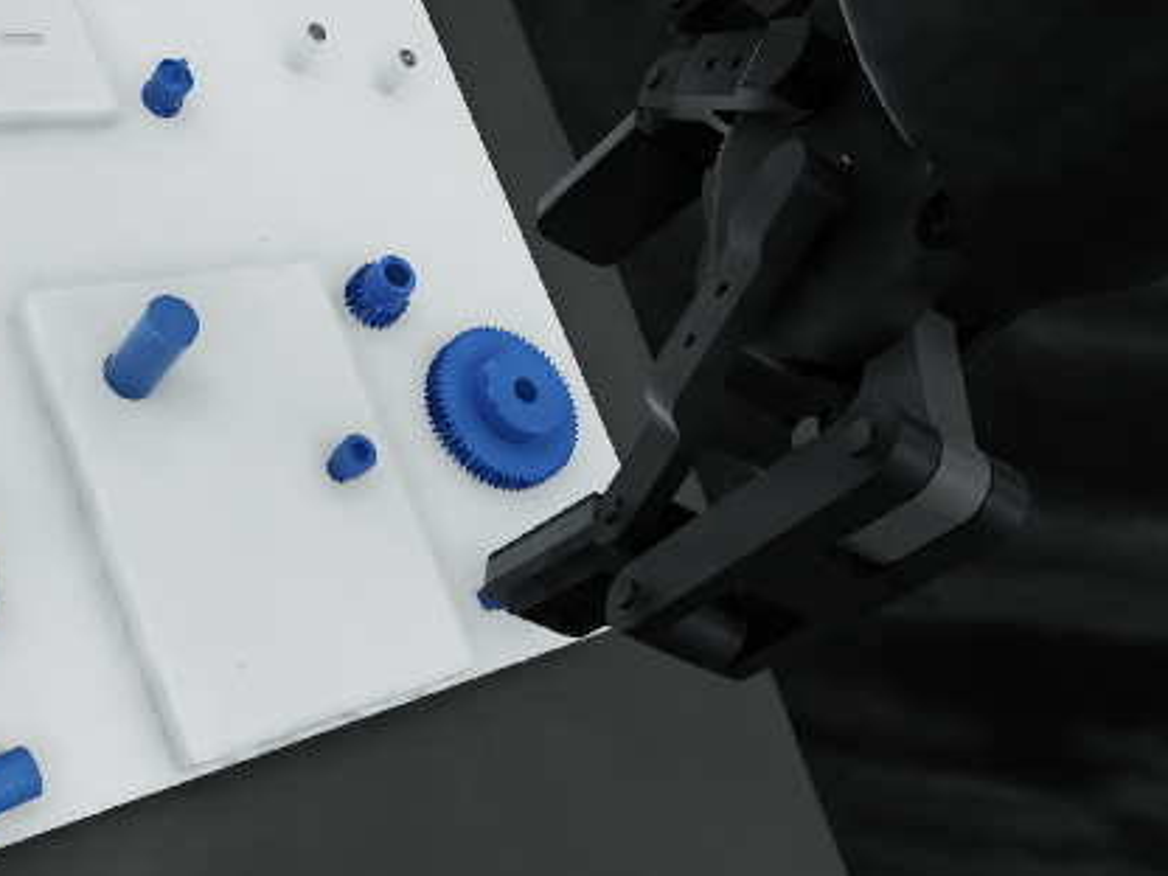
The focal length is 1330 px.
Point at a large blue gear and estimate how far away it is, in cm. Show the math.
Location: (532, 422)
Opposite edges: (441, 348), (561, 468)
Span in the image = √((561 - 441)² + (468 - 348)²) = 170 px
Real span ≈ 6.2 cm
Distance = focal length × real span / span in the image = 1330 × 6.2 / 170 = 48.5 cm
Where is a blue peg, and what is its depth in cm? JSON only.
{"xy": [133, 363], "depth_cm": 38.8}
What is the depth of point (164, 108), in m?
0.460
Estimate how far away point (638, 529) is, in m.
0.215
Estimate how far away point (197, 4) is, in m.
0.489
